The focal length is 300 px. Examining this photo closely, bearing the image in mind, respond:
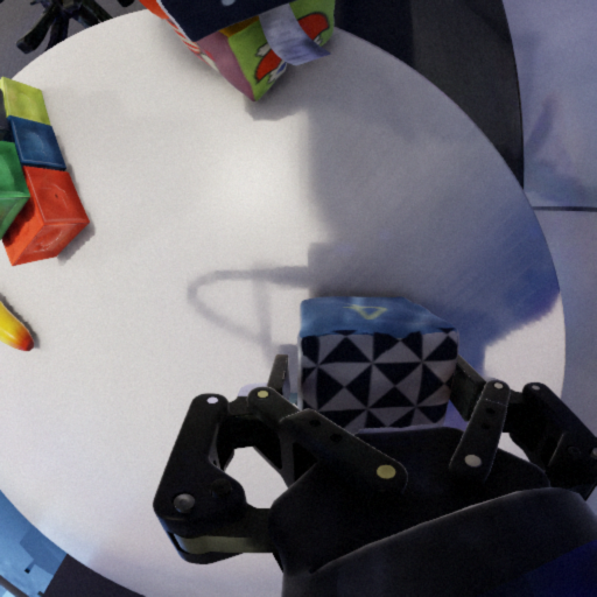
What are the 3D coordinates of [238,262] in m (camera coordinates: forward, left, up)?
(0.205, 0.041, 0.024)

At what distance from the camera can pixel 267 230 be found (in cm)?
19.9

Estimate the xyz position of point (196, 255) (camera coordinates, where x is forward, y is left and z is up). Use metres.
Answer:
(0.205, 0.072, 0.030)

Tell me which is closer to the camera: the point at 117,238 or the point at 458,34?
the point at 117,238

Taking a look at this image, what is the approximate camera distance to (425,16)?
708mm

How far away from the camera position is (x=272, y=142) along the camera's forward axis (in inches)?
7.27

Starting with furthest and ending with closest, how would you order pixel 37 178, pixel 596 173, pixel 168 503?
pixel 596 173 → pixel 37 178 → pixel 168 503

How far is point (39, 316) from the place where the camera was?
222 millimetres

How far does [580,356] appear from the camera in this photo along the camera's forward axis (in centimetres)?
56.5

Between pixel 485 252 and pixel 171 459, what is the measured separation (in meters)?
0.23

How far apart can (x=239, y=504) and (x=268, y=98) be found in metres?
0.22

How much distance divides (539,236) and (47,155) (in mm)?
412

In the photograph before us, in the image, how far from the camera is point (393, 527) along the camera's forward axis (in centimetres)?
5.4

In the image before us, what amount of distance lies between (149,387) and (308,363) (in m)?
0.17

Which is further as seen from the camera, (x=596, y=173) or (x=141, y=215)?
(x=596, y=173)

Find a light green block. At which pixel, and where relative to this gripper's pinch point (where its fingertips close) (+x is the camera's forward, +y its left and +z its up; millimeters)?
[23,96], offset (-23, 280, 213)

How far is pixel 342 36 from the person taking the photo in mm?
162

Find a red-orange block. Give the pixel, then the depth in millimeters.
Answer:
[40,226], 147 millimeters

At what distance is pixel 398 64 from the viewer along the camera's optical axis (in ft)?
0.55
